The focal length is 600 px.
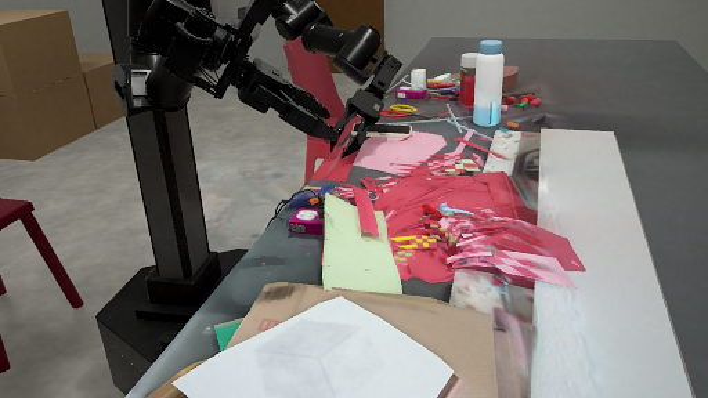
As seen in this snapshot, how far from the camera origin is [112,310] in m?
1.71

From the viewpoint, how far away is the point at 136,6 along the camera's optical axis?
1.11 meters

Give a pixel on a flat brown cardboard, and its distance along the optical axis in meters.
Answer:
(458, 326), 0.881 meters

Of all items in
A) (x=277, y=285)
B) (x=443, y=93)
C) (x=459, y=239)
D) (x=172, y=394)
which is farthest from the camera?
(x=443, y=93)

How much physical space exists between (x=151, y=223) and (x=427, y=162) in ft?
2.42

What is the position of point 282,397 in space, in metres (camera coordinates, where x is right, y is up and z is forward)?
(-0.089, -0.247, 0.750)

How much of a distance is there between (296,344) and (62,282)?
1652 millimetres

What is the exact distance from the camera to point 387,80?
4.926ft

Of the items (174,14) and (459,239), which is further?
(459,239)

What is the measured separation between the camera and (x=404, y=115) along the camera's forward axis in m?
1.84

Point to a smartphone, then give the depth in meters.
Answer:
(396, 129), 1.713 meters

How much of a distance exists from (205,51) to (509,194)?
2.386 feet

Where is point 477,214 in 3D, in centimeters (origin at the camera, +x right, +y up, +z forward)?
(25.0, -3.2, 122.0)

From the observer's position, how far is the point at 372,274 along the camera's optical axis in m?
1.04

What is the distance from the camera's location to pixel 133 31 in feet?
3.69

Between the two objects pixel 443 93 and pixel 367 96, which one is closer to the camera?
pixel 367 96

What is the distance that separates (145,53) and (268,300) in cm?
53.8

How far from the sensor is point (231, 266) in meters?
1.90

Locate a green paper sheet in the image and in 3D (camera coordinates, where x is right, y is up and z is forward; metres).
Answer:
(354, 263), at (0.001, -0.114, 1.066)

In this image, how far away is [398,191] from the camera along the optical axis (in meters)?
1.35

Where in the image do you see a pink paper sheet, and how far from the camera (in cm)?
(379,158), 155.9 cm

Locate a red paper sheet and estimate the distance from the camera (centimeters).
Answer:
(339, 170), 148.4 centimeters
